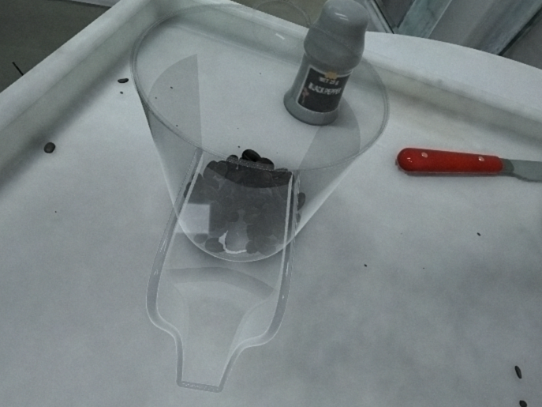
Operator: Please report the distance between the lens and the spot at (375, 341). Reply in plain English.
Robot: I'd estimate 14.1 cm.
Operator: Please report the distance between the lens and the spot at (469, 127). Reply in plain English.
Robot: I'd estimate 25.8 cm.
Operator: Please report the distance between the lens and the spot at (170, 7). Reply in plain English.
Robot: I'd estimate 24.2 cm.
